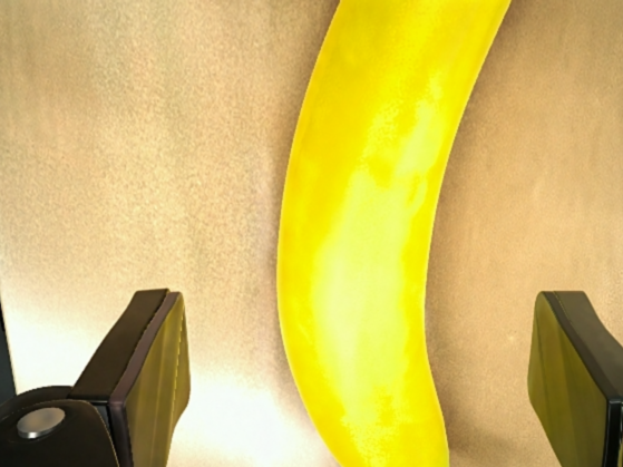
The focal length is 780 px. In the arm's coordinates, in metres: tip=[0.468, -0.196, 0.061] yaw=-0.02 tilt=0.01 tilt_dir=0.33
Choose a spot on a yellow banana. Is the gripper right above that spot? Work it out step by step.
Yellow banana: at (341, 244)
Going straight down, the gripper lands at: (357, 269)
Error right in the image ≈ -0.004 m
Error up in the image ≈ 0.005 m
Image right, in the arm's axes = (cos(yaw), sin(yaw)) = (cos(-0.02), sin(-0.02)) = (1.000, -0.020)
Image up, in the arm's axes = (-sin(yaw), cos(yaw)) = (0.020, 1.000)
Move = error right * image right + error up * image up = -0.004 * (1.000, -0.020) + 0.005 * (0.020, 1.000) = (-0.004, 0.005) m
Goal = tip + move = (0.468, -0.196) + (-0.004, 0.005) = (0.464, -0.191) m
Length of the move = sqrt((-0.004)^2 + 0.005^2) = 0.006 m
Lined up (within 0.02 m)? 0.006 < 0.02, so yes
